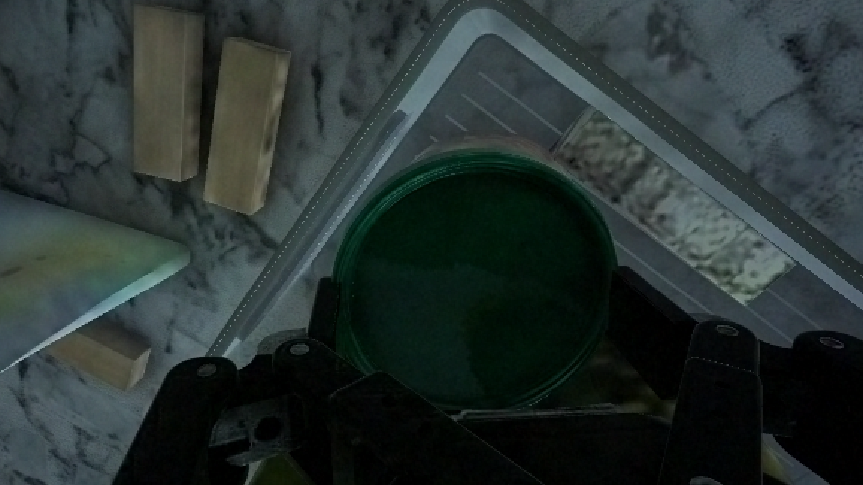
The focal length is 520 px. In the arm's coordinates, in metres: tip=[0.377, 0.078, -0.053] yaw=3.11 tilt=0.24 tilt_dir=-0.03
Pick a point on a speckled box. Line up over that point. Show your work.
Speckled box: at (639, 170)
Spot straight below the gripper: (470, 243)
Offset right in the picture ≈ 0.061 m
Offset up in the picture ≈ 0.028 m
Picture right, in the arm's axes = (cos(yaw), sin(yaw)) = (cos(3.11), sin(3.11)) = (-1.000, 0.032)
Picture up, in the arm's axes = (-sin(yaw), cos(yaw)) = (-0.032, -1.000)
Move = offset right × picture right + offset up × picture up = 0.061 × (-1.000, 0.032) + 0.028 × (-0.032, -1.000) = (-0.062, -0.026) m
New position = tip + move = (0.377, 0.078) + (-0.062, -0.026) = (0.315, 0.052) m
Length of the move = √((-0.062)² + (-0.026)²) = 0.067 m
Already lined up (within 0.02 m)? 0.067 ≥ 0.02, so no
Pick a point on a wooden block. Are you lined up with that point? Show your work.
Wooden block: at (154, 72)
Spot straight below the gripper: (470, 243)
Offset right in the picture ≈ -0.139 m
Offset up in the picture ≈ 0.066 m
Picture right, in the arm's axes = (cos(yaw), sin(yaw)) = (cos(3.11), sin(3.11)) = (-1.000, 0.032)
Picture up, in the arm's axes = (-sin(yaw), cos(yaw)) = (-0.032, -1.000)
Move = offset right × picture right + offset up × picture up = -0.139 × (-1.000, 0.032) + 0.066 × (-0.032, -1.000) = (0.137, -0.070) m
New position = tip + move = (0.377, 0.078) + (0.137, -0.070) = (0.514, 0.008) m
Length of the move = √(0.137² + (-0.070)²) = 0.154 m
Lined up (within 0.02 m)? 0.154 ≥ 0.02, so no
